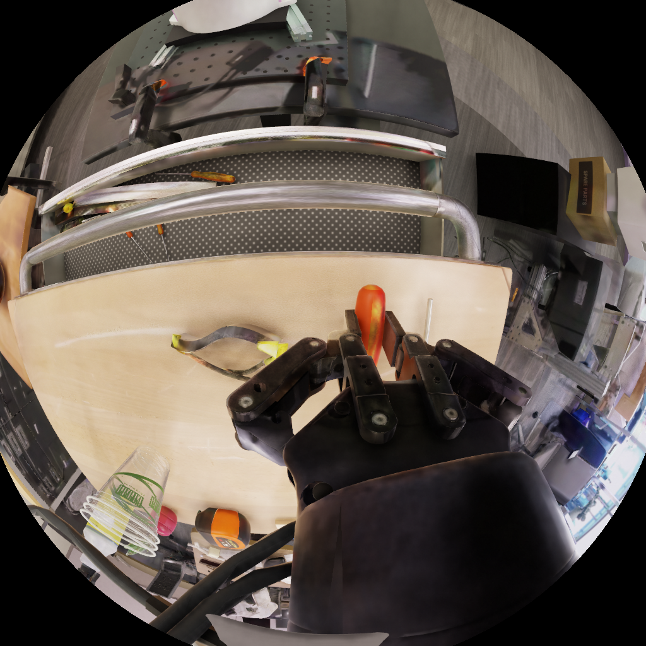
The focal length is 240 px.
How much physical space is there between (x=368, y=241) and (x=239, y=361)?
0.691 ft

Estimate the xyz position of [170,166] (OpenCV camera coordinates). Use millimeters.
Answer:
(-205, -211, 227)

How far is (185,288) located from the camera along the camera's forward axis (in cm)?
17.1

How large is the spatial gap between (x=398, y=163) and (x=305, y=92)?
15.1 centimetres

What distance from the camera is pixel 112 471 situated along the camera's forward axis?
0.240 meters

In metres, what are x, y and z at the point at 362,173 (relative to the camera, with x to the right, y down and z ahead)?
(0.050, -0.190, 0.261)

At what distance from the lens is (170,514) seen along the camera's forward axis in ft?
0.846

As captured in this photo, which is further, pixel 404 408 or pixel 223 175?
pixel 223 175

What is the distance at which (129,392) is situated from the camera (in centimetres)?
19.5

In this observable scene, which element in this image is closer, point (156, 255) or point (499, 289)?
point (499, 289)

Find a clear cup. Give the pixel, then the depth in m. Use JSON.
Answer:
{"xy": [142, 506], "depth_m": 0.145}

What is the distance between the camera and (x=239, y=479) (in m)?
0.246

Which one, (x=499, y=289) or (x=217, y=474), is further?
(x=217, y=474)

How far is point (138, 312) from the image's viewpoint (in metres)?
0.171

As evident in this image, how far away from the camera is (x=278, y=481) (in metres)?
0.250

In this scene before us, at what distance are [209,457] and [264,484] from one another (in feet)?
0.257

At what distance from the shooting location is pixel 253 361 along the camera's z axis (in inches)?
7.69

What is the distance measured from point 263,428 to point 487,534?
7.6cm
